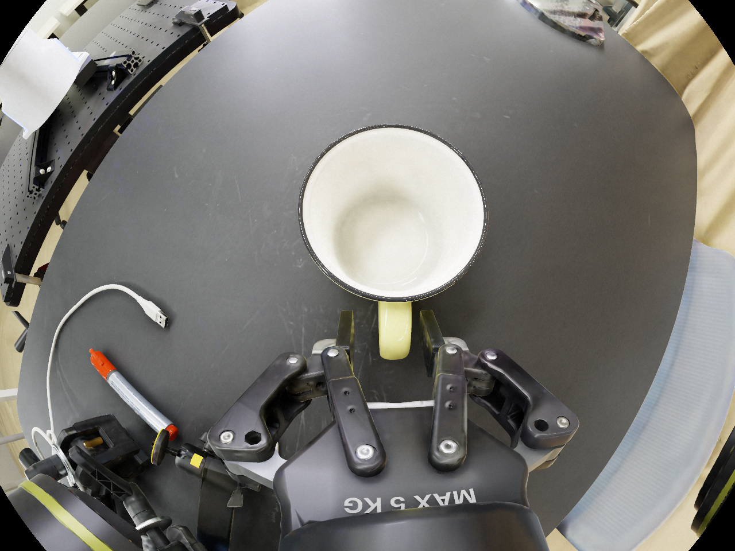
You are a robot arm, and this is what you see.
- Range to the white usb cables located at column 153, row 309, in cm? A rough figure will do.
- Close to 21 centimeters.
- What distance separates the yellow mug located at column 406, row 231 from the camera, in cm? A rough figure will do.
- I'd estimate 22 centimeters.
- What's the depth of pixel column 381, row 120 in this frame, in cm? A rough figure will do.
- Approximately 24 centimeters.
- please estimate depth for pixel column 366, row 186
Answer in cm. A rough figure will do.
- Roughly 20 centimeters.
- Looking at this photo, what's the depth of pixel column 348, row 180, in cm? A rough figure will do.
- Its depth is about 18 centimeters.
